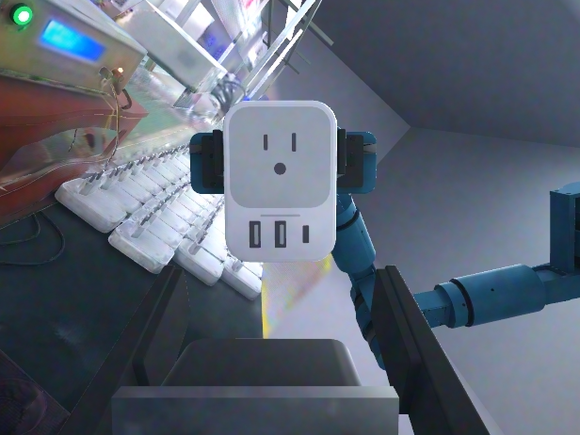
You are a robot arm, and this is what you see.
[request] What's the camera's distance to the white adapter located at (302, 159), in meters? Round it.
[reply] 0.19
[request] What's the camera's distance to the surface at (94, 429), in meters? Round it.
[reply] 0.08
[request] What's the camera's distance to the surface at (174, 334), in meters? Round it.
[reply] 0.12
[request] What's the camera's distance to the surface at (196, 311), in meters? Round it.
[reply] 0.50
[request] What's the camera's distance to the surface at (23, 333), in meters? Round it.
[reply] 0.31
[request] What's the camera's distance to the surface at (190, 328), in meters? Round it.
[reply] 0.47
